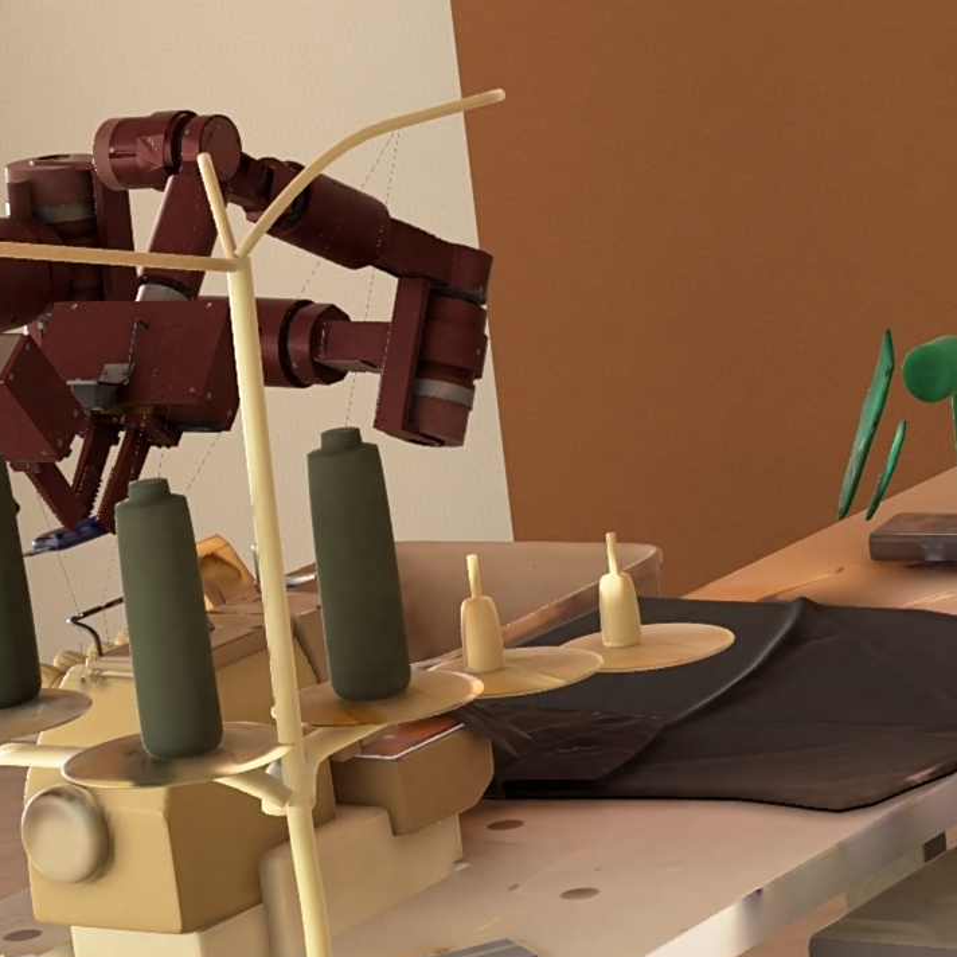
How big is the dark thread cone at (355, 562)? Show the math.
Real size ≈ 16.9 cm
Endpoints: (339, 427), (373, 700)
Size in the image = √((373 - 339)² + (700 - 427)²) = 275 px
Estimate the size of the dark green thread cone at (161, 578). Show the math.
Real size ≈ 16.7 cm
Endpoints: (148, 478), (185, 757)
Size in the image = √((185 - 148)² + (757 - 478)²) = 281 px
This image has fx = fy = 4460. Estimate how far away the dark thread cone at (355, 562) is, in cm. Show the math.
Distance = focal length × real size / size in the image = 4460 × 16.9 / 275 = 274.1 cm
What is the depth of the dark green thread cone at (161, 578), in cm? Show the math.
Distance = focal length × real size / size in the image = 4460 × 16.7 / 281 = 265.1 cm
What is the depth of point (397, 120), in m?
2.767
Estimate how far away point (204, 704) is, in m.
2.642
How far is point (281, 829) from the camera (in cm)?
301.4
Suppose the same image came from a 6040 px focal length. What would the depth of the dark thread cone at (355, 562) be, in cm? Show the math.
Distance = focal length × real size / size in the image = 6040 × 16.9 / 275 = 371.2 cm
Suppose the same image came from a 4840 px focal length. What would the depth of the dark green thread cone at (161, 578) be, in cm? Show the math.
Distance = focal length × real size / size in the image = 4840 × 16.7 / 281 = 287.6 cm
